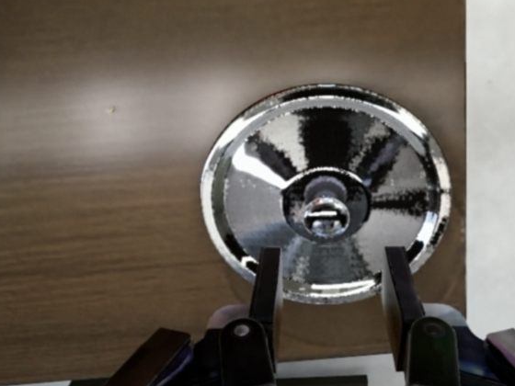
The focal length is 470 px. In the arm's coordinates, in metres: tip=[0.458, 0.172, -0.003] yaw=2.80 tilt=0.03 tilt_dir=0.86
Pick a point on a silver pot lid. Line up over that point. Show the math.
Silver pot lid: at (323, 196)
Going straight down, the gripper lands at: (330, 239)
Error right in the image ≈ -0.003 m
Error up in the image ≈ 0.020 m
Image right, in the arm's axes = (cos(yaw), sin(yaw)) = (cos(2.80), sin(2.80)) = (-0.942, 0.335)
Image up, in the arm's axes = (-sin(yaw), cos(yaw)) = (-0.335, -0.942)
Move = error right × image right + error up × image up = -0.003 × (-0.942, 0.335) + 0.020 × (-0.335, -0.942) = (-0.004, -0.020) m
New position = tip + move = (0.458, 0.172) + (-0.004, -0.020) = (0.454, 0.152) m
Length of the move = √((-0.004)² + (-0.020)²) = 0.02040 m
Lined up to begin with (within 0.02 m)? 0.02040 ≥ 0.02, so no
